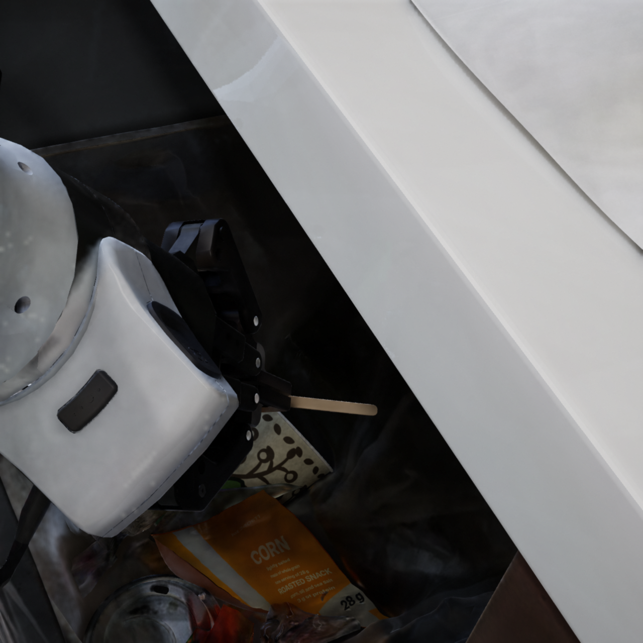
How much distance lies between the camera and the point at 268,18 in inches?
10.46

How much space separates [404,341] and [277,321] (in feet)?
1.764

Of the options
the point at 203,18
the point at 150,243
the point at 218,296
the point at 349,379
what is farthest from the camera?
the point at 349,379

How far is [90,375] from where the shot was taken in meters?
0.365

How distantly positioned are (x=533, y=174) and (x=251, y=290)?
300mm

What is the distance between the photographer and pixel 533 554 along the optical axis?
0.224 meters

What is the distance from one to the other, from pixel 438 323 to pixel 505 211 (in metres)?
0.026

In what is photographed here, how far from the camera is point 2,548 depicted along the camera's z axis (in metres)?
0.513

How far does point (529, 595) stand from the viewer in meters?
0.249

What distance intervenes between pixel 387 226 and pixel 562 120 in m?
0.046

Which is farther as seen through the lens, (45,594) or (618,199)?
(45,594)

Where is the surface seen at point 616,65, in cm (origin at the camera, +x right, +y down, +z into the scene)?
(6.7, -5.8, 26.8)

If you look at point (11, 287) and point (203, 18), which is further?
point (11, 287)

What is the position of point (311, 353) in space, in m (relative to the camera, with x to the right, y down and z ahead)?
(-0.007, 0.021, 0.785)

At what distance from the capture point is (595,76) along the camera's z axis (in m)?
0.263

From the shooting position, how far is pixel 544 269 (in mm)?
224

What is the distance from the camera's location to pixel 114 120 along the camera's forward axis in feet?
2.322
